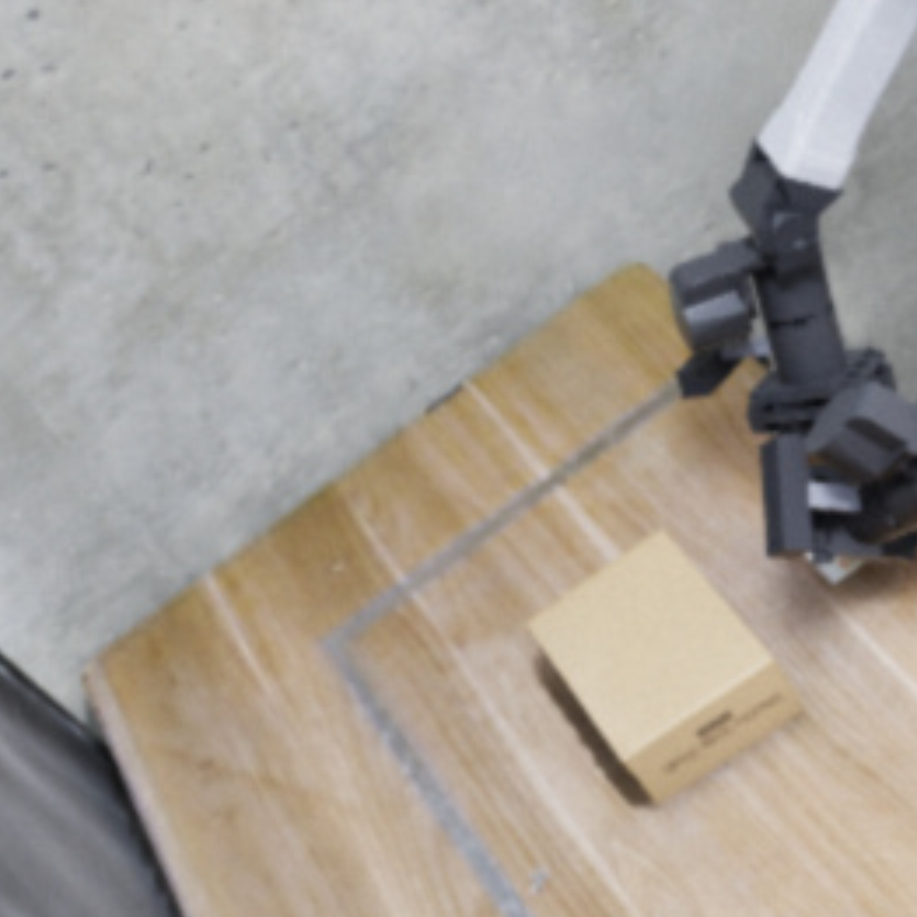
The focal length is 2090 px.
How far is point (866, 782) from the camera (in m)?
1.616
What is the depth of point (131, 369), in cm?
208.9
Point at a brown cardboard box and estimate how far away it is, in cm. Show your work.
Pixel: (663, 684)
Endpoints: (592, 717), (734, 616)
Size in the image = sqrt((734 - 592)^2 + (717 - 616)^2) = 174 px
Actual size: about 14.1 cm
Distance = focal length * actual size / size in the image = 2090 * 14.1 / 174 = 169.4 cm
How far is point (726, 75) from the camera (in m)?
2.091
